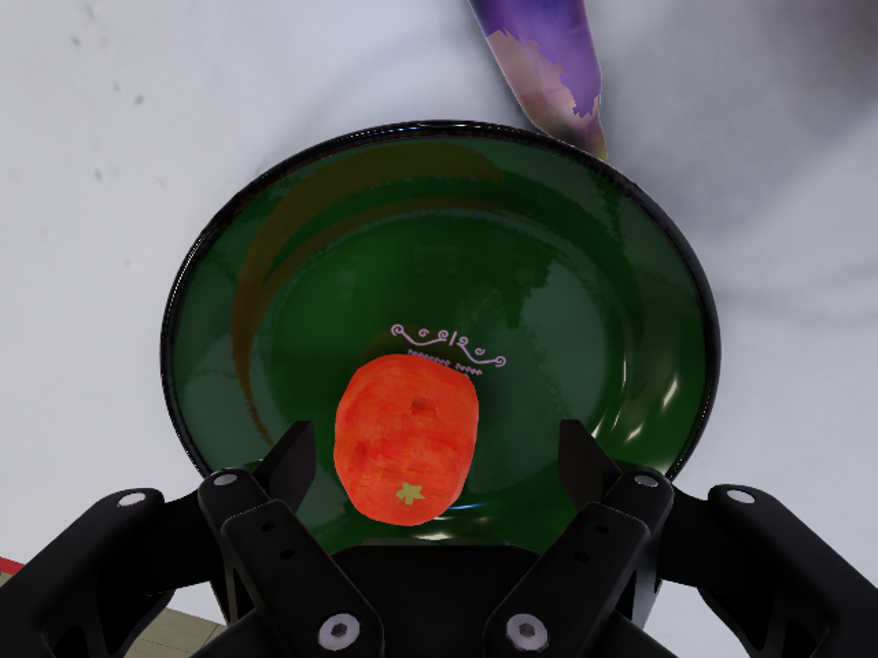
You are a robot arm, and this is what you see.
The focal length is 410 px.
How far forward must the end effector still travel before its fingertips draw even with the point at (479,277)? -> 1 inch
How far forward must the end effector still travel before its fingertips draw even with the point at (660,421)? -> 1 inch
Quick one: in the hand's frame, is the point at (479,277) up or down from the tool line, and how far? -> up: 2 inches
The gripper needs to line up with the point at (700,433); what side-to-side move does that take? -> right: 4 inches
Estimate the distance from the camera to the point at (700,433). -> 7 inches
